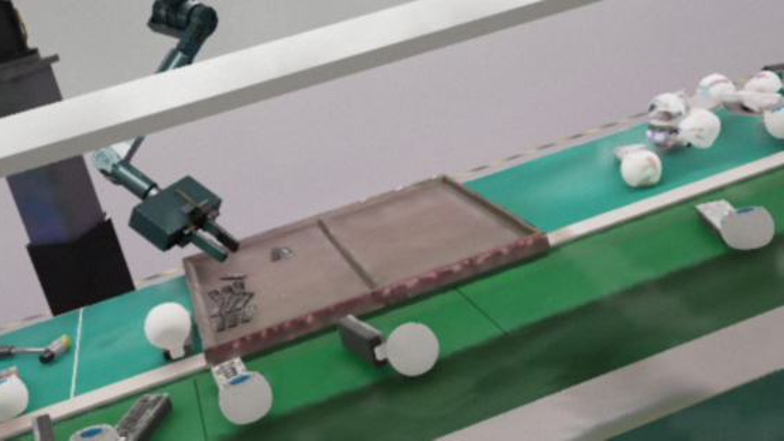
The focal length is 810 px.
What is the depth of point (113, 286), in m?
1.76
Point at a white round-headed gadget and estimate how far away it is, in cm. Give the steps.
Location: (757, 226)
Endpoints: (730, 247), (736, 209)
Span in pixels = √((736 - 730)² + (247 - 209)²) = 38 px
Physical span ≈ 5.1 cm
Distance = focal length × physical span / span in pixels = 810 × 5.1 / 38 = 108.7 cm
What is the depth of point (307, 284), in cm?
132.4
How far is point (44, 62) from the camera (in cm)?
163.8
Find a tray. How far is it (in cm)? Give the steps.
Location: (295, 297)
Endpoints: (195, 313), (501, 206)
Span in pixels = √((501 - 195)² + (313 - 206)²) = 324 px
Physical span ≈ 54.7 cm
Distance = focal length × physical span / span in pixels = 810 × 54.7 / 324 = 136.8 cm
